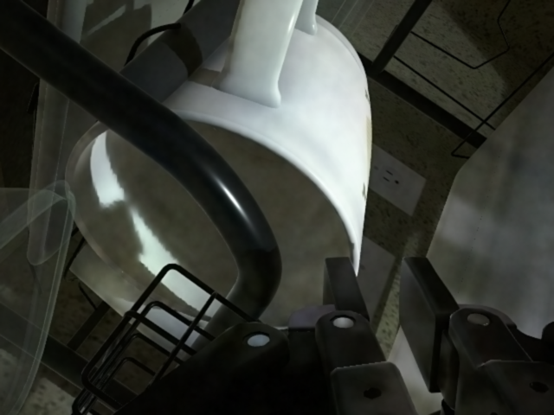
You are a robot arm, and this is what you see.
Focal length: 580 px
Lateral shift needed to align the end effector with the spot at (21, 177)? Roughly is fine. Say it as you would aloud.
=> Eighteen centimetres to the left
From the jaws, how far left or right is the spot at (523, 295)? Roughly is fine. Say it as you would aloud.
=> Nine centimetres to the right
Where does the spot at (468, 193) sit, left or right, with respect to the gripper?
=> Right
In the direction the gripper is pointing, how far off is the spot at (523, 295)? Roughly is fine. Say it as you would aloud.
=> Nine centimetres
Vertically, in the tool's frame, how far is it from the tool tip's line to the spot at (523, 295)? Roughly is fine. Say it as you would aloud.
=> Five centimetres down
